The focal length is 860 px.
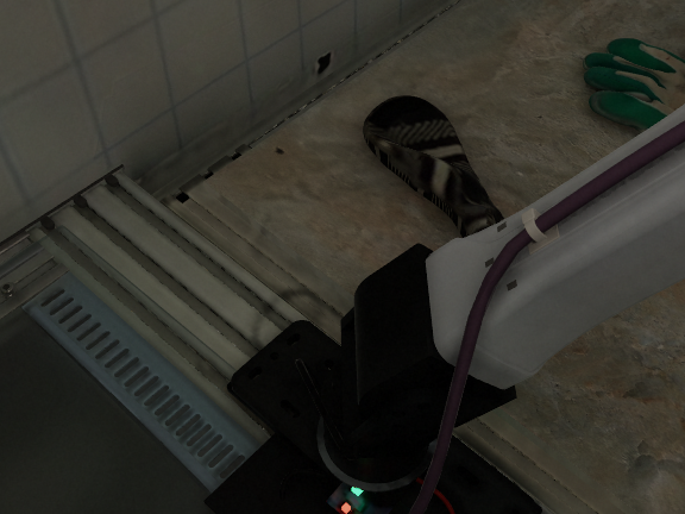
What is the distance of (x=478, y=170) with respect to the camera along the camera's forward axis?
689 mm

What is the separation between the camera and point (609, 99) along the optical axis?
0.716 m

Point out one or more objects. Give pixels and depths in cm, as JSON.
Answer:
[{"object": "black striped sock", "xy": [446, 176], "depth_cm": 65.0}]

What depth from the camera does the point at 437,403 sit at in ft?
1.329

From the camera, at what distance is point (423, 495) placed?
1.291 ft

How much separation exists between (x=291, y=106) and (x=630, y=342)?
38.4 centimetres

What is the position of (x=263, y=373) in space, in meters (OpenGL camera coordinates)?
(-0.051, -0.074, -0.556)

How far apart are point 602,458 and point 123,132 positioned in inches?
16.73

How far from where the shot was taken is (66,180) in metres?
0.660

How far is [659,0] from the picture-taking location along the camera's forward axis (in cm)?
83.0

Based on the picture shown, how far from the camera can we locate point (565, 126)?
720 mm

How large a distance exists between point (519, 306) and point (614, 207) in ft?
0.195

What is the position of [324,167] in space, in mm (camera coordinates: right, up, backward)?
(-15, 72, -694)

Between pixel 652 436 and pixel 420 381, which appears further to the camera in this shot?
pixel 652 436

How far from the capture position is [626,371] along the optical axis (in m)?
0.570

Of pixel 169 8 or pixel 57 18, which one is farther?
pixel 169 8

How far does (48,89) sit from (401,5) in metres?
0.395

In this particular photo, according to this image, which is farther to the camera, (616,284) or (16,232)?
(16,232)
